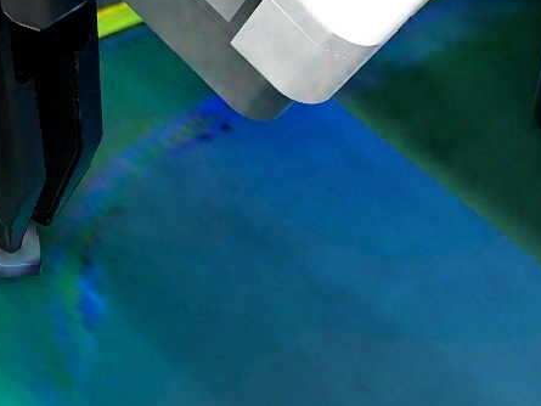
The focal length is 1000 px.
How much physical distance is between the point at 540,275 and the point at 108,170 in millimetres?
117

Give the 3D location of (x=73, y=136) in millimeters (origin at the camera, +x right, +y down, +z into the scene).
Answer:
(-42, -14, 214)

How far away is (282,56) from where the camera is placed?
0.439ft

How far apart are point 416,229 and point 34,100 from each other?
4.56 inches

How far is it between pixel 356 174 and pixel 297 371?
0.233 feet

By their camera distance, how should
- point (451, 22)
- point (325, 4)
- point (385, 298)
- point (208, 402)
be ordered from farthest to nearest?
point (451, 22)
point (385, 298)
point (208, 402)
point (325, 4)

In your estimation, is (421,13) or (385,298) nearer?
(385,298)

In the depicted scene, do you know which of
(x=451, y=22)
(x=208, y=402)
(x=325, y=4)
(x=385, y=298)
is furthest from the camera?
(x=451, y=22)

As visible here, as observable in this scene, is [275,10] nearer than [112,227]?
Yes

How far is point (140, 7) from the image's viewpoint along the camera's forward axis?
148mm

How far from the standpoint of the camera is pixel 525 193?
29.8 centimetres

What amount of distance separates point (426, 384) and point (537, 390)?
28mm

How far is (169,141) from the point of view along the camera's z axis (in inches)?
10.81

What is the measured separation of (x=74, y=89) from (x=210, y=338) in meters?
0.066

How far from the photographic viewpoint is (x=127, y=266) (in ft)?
0.790

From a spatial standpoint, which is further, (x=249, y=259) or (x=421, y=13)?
(x=421, y=13)

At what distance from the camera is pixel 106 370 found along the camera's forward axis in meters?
0.219

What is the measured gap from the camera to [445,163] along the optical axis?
30.1cm

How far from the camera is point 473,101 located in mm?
326

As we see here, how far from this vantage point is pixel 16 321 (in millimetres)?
224

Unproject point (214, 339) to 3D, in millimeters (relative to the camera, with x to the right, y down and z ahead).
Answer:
(-13, 32, 230)

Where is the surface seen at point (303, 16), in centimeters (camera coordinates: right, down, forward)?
(0.4, -2.4, 12.8)

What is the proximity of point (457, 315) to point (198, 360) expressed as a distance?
0.222 ft
